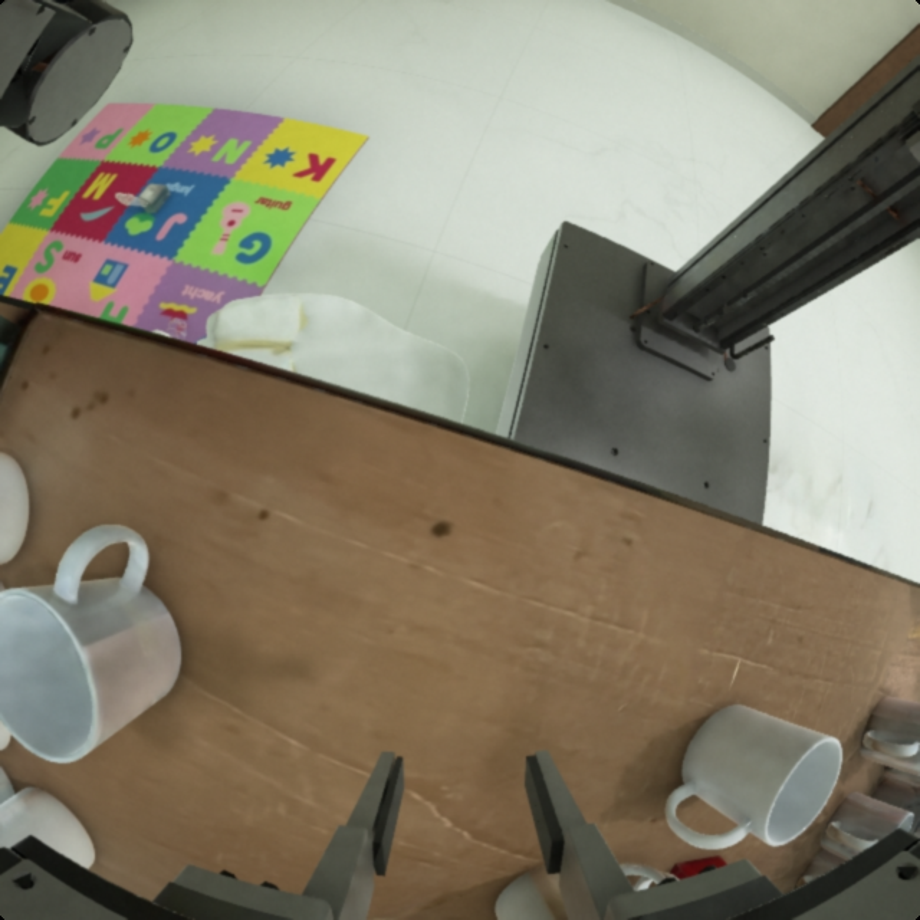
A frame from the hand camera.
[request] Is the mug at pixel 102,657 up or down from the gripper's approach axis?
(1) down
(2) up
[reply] 2
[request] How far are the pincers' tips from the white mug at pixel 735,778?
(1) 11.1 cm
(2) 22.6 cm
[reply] 2
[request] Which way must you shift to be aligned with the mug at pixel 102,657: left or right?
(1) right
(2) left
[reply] 2
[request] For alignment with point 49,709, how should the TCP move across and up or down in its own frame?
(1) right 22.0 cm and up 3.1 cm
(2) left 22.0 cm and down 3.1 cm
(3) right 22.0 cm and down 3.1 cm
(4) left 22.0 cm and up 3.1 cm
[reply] 2
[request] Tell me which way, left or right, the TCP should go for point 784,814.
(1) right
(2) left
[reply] 1
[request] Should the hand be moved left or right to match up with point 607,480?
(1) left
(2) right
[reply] 2
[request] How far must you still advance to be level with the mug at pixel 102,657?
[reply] 1.6 cm
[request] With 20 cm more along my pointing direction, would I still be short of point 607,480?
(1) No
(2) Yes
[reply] 1
